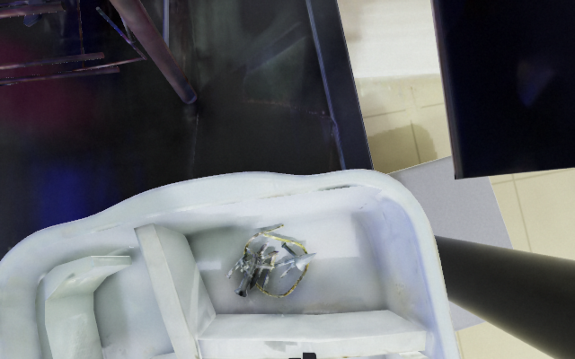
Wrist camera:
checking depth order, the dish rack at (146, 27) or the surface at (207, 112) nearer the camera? The dish rack at (146, 27)
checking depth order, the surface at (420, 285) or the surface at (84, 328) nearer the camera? The surface at (420, 285)
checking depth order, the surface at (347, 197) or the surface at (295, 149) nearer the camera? The surface at (347, 197)
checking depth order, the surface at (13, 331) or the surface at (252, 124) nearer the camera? The surface at (13, 331)
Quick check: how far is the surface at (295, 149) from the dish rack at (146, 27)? About 13.7 centimetres
